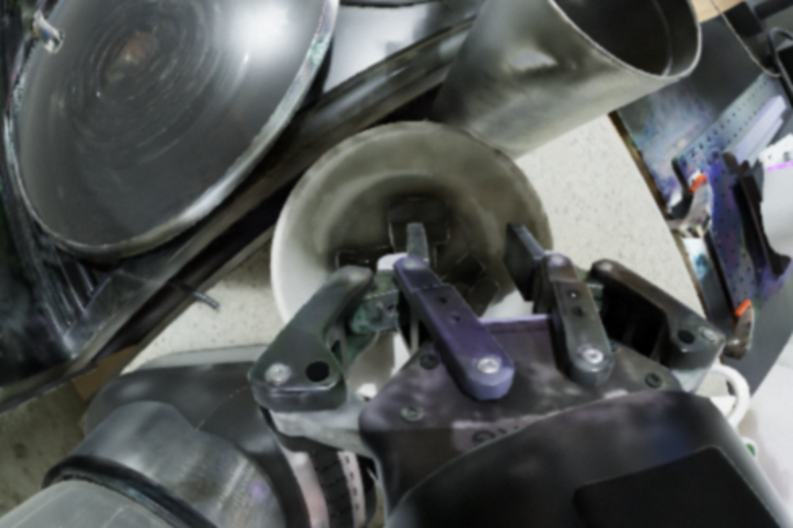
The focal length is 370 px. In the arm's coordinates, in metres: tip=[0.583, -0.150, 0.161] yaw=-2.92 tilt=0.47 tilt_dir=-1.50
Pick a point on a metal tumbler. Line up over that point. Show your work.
Metal tumbler: pixel (578, 17)
Where the gripper would land: (431, 242)
Gap right in the picture ≈ 0.059 m
Gap up in the picture ≈ 0.116 m
Picture right, in the arm's axes = (cos(yaw), sin(yaw)) = (cos(-2.92), sin(-2.92)) = (-0.976, -0.220)
Picture up, in the arm's axes = (-sin(yaw), cos(yaw)) = (0.220, -0.976)
Move = gap right × picture right + gap up × picture up = 0.059 × (-0.976, -0.220) + 0.116 × (0.220, -0.976) = (-0.032, -0.126) m
Goal = tip + move = (0.583, -0.150) + (-0.032, -0.126) = (0.551, -0.276) m
Distance to move = √((-0.032)² + (-0.126)²) = 0.130 m
Lined up to begin with (within 0.02 m)? 0.130 ≥ 0.02, so no
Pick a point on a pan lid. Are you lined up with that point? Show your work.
Pan lid: pixel (158, 31)
Where the gripper would land: (431, 242)
Gap right in the picture ≈ -0.176 m
Gap up in the picture ≈ 0.128 m
Picture right, in the arm's axes = (cos(yaw), sin(yaw)) = (cos(-2.92), sin(-2.92)) = (-0.976, -0.220)
Picture up, in the arm's axes = (-sin(yaw), cos(yaw)) = (0.220, -0.976)
Move = gap right × picture right + gap up × picture up = -0.176 × (-0.976, -0.220) + 0.128 × (0.220, -0.976) = (0.200, -0.086) m
Goal = tip + move = (0.583, -0.150) + (0.200, -0.086) = (0.783, -0.236) m
Distance to move = √(0.200² + (-0.086)²) = 0.218 m
Lined up (within 0.02 m)? 0.218 ≥ 0.02, so no
